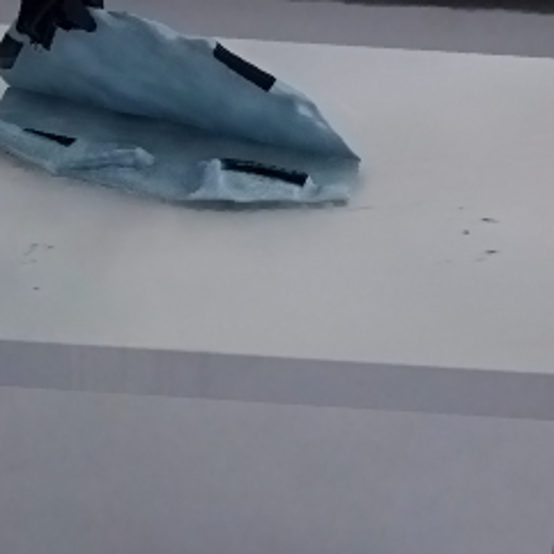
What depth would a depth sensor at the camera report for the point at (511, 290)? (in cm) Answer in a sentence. From the look of it, the point at (511, 290) is 96.4 cm from the camera.
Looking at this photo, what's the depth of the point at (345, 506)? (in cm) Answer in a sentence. The distance between the lens and the point at (345, 506) is 196.2 cm.
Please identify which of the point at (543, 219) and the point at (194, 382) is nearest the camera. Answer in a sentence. Of the point at (194, 382) and the point at (543, 219), the one nearer the lens is the point at (194, 382).
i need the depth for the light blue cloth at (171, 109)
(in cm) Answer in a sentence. The estimated depth of the light blue cloth at (171, 109) from the camera is 115.1 cm.
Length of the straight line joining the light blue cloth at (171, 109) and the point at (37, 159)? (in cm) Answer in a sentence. distance from the light blue cloth at (171, 109) to the point at (37, 159) is roughly 11.3 cm
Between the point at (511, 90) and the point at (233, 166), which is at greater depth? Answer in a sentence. Out of the point at (511, 90) and the point at (233, 166), the one further from the camera is the point at (511, 90).
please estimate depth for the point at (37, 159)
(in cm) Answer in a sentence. Measured from the camera, the point at (37, 159) is 110.7 cm away.
